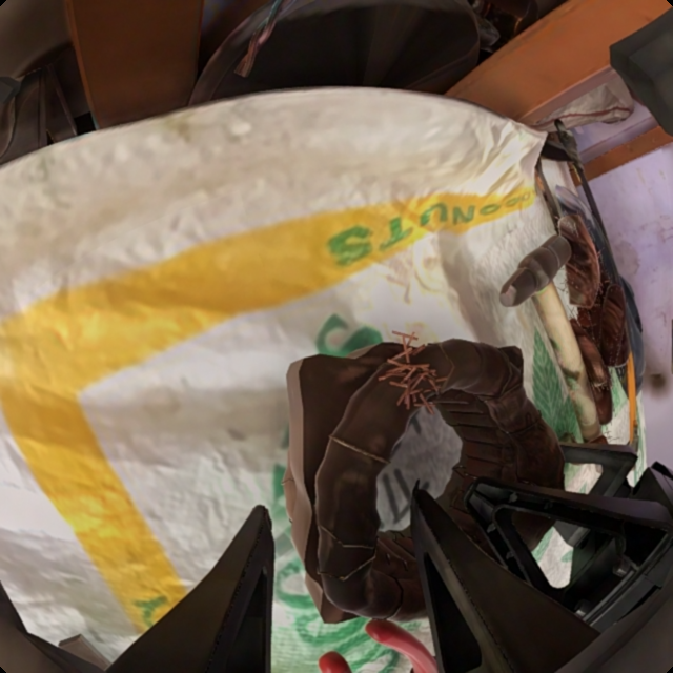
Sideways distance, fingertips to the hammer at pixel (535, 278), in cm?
14.3 cm right.
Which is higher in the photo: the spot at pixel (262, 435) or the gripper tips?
The spot at pixel (262, 435).
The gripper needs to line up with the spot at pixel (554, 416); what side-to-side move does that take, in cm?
18.1 cm right.
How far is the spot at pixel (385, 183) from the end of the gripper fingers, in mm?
139 mm.
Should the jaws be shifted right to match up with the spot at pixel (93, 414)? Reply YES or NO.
NO.
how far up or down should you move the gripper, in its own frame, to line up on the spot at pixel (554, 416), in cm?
6.1 cm down.
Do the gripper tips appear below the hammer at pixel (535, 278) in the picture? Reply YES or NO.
YES.
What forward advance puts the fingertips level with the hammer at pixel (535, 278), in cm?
12.6 cm.
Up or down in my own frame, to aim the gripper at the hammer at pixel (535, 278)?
Up.
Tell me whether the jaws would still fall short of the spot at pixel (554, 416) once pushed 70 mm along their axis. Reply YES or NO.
YES.
